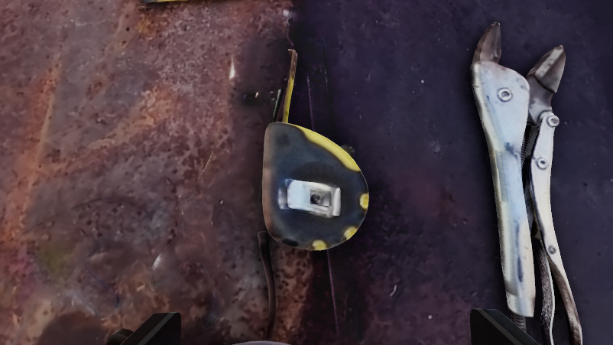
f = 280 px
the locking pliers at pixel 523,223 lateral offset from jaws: right by 13.4cm
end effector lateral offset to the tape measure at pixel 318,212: left by 0.2cm
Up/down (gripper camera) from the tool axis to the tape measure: up
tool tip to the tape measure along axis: 7.7cm
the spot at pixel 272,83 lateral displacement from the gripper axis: left by 3.8cm
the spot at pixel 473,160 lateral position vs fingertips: right by 11.3cm
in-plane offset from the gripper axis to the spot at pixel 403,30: right by 6.6cm / up by 15.6cm
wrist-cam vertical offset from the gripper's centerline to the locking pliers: up by 1.1cm
